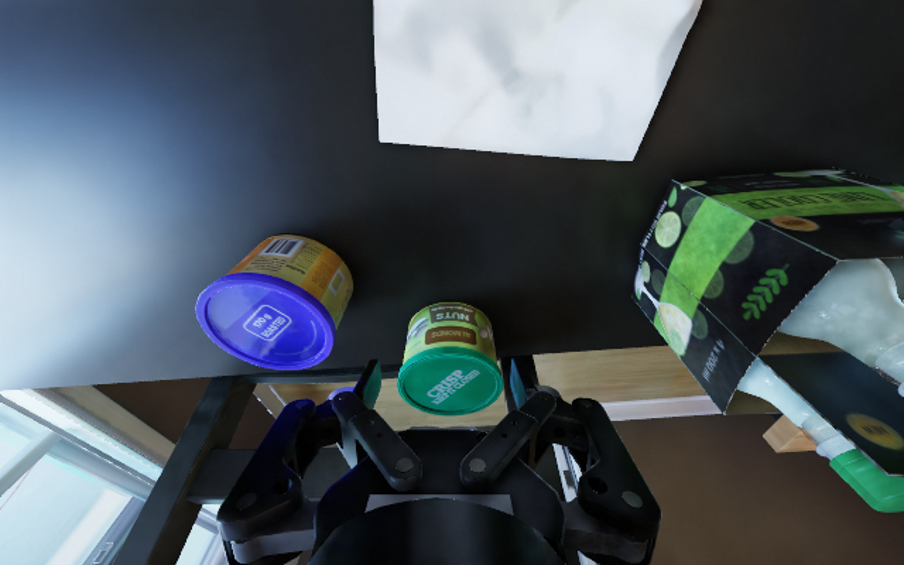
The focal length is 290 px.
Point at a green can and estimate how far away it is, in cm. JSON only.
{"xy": [473, 328], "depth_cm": 24.6}
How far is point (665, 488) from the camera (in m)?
1.358
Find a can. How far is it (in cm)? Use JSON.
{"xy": [307, 269], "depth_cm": 20.3}
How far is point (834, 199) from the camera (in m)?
0.153
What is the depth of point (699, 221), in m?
0.177
